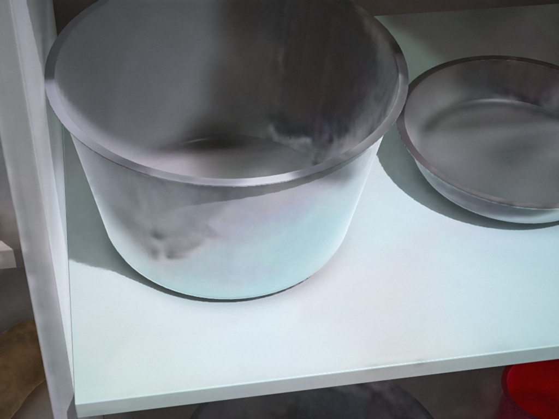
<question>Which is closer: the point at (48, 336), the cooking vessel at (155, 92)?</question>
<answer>Out of the point at (48, 336) and the cooking vessel at (155, 92), closest to the camera is the point at (48, 336).</answer>
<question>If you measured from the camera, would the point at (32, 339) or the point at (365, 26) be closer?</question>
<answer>Between the point at (32, 339) and the point at (365, 26), the lens is nearest to the point at (365, 26).</answer>
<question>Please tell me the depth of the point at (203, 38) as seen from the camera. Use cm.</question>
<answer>In this image, the depth of the point at (203, 38) is roughly 86.4 centimetres.</answer>
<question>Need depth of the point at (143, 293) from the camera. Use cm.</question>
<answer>Seen from the camera, the point at (143, 293) lies at a depth of 78.7 centimetres.</answer>
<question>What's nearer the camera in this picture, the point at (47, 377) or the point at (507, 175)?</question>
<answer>Looking at the point at (47, 377) and the point at (507, 175), the camera sits closer to the point at (47, 377).</answer>
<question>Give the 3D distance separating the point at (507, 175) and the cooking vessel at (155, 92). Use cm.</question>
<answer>The point at (507, 175) and the cooking vessel at (155, 92) sit about 31.0 centimetres from each other.</answer>
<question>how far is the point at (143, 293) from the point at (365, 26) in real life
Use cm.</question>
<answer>Going straight from the point at (365, 26) to the point at (143, 293) covers 26.6 centimetres.</answer>
